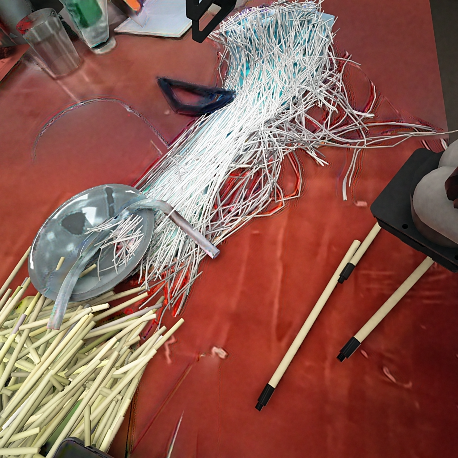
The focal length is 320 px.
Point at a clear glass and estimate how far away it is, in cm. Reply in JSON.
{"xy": [36, 29], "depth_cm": 66.3}
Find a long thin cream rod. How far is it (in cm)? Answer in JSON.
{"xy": [384, 311], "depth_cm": 29.3}
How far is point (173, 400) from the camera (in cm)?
32.3
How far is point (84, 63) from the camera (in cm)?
75.9
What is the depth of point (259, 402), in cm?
29.8
